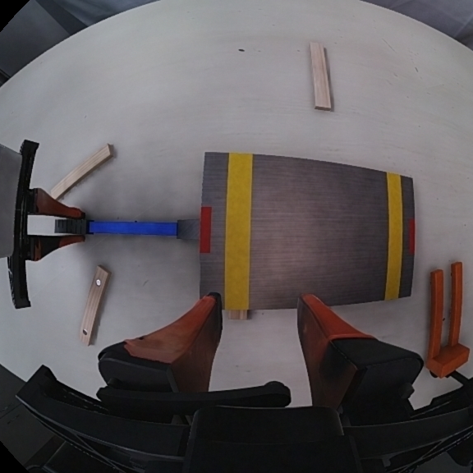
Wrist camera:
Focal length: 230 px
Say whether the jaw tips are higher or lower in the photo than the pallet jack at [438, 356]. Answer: Higher.
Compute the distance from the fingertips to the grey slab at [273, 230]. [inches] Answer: Approximately 2.6 inches.
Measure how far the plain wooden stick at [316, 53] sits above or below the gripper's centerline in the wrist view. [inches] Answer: Up by 8.8 inches.
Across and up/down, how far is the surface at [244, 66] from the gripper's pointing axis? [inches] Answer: Left by 0.8 inches, up by 7.8 inches.
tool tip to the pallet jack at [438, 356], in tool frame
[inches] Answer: Right by 8.9 inches, down by 5.2 inches, forward by 1.7 inches.
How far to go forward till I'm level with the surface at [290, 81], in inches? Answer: Approximately 5.9 inches.
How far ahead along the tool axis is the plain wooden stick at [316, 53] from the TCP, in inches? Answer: Approximately 6.2 inches.
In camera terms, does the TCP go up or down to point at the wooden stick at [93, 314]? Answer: Down.
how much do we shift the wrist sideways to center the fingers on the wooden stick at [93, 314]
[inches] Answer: Left by 7.6 inches.
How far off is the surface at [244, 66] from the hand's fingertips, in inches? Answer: Approximately 10.0 inches.
